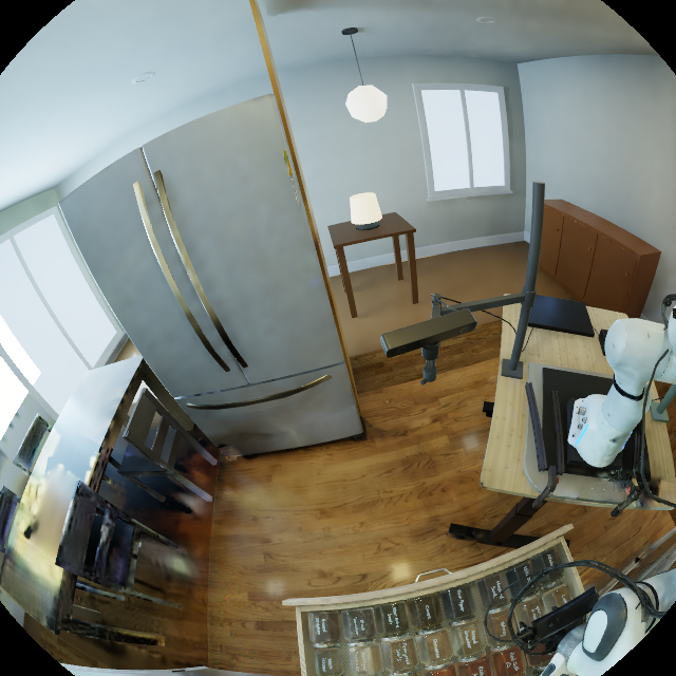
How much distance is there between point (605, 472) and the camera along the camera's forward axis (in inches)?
19.28

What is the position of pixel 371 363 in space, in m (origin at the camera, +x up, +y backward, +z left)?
(-0.200, -2.265, -0.257)

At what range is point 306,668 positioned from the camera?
0.352 metres

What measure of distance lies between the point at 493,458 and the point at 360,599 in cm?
49.3

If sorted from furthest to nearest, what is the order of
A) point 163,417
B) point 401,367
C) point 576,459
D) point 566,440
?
point 401,367, point 163,417, point 566,440, point 576,459

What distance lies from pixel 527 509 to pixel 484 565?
423 millimetres

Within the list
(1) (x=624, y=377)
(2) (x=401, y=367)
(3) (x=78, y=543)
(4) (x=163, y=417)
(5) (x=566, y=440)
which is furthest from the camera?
(2) (x=401, y=367)

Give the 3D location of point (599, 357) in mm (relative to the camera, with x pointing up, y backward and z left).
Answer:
(-75, -817, -1001)

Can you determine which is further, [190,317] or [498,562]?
[190,317]

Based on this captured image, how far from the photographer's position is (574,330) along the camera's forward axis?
0.933m

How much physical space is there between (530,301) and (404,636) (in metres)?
0.908

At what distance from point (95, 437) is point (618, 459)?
84.50 inches

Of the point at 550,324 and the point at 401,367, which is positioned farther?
the point at 401,367

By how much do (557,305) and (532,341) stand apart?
0.296m

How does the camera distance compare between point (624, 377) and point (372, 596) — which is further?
point (372, 596)

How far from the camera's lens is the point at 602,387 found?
68.6 cm

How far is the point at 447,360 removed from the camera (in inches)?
83.28

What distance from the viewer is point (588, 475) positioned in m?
0.513

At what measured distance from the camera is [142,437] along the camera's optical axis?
46.02 inches

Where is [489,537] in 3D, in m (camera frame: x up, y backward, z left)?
(-0.935, -1.037, -0.712)

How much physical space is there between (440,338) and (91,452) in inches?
65.53

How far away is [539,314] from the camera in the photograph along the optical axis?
41.55 inches

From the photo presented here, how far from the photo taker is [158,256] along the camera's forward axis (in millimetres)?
857
